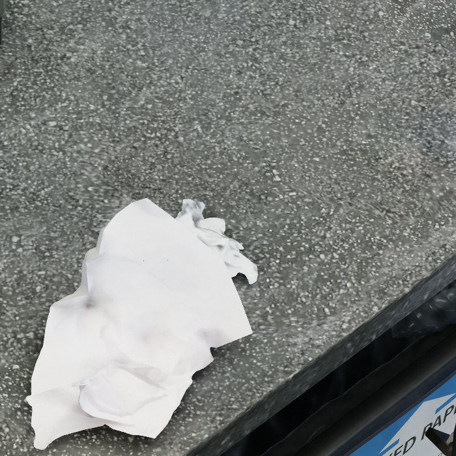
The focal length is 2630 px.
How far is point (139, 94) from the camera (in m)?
2.054
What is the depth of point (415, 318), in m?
2.215
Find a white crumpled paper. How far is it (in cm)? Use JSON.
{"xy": [93, 333], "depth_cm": 185.1}
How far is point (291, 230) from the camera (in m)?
1.978
